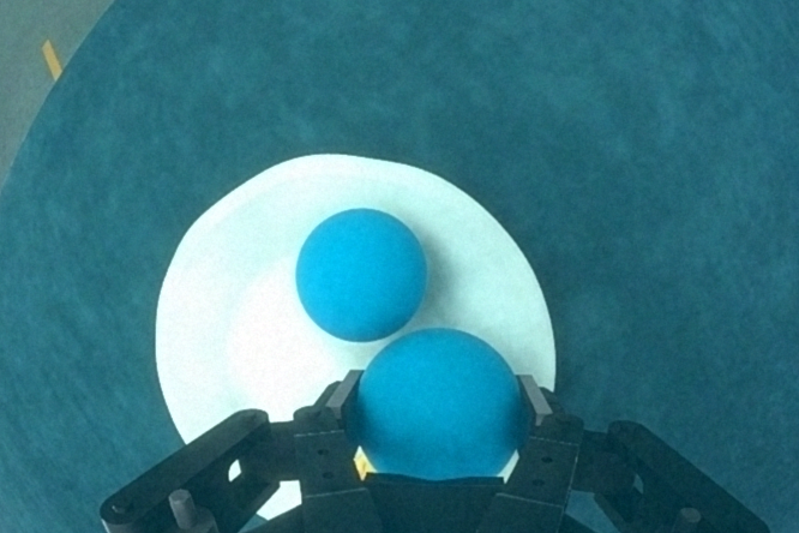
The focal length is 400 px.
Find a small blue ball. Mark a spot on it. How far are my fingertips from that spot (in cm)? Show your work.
Where the fingertips would meet: at (440, 399), depth ≈ 15.1 cm
Small blue ball: at (376, 256), depth ≈ 12.6 cm
Ahead = object depth - fingertip depth = 12.6 - 15.1 = -2.5 cm
Right of the fingertips ≈ -2.0 cm
Down from the fingertips ≈ -5.1 cm
Distance = sqrt(ahead^2 + right^2 + down^2) = sqrt((-2.5)^2 + (-2.0)^2 + (-5.1)^2) = 6.0 cm
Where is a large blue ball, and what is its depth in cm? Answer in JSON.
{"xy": [420, 391], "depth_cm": 11.6}
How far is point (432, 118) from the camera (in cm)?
16.1
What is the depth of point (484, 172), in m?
0.166
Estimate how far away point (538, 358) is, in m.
0.166
